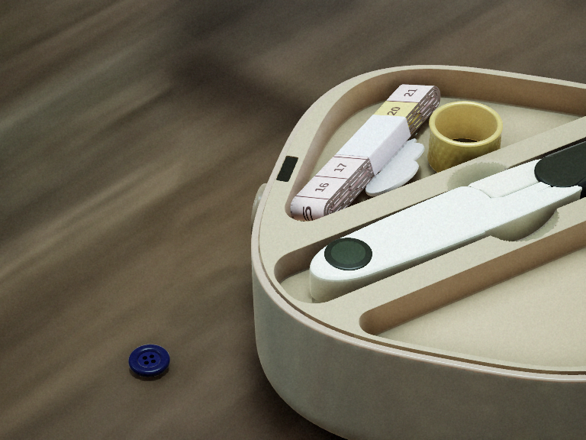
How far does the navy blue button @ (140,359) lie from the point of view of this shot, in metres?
Roughly 0.446 m.
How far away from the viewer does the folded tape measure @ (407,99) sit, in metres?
0.466 m.
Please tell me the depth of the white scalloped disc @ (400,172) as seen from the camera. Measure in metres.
Maybe 0.441 m.
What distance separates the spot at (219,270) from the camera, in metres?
About 0.475 m from the camera.
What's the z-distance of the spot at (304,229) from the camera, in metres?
I'd say 0.423 m.
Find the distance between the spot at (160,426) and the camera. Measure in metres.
I'd say 0.431 m.
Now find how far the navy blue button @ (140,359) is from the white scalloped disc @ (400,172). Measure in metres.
Around 0.086 m, point to point.
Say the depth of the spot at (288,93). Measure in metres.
Roughly 0.539 m from the viewpoint.
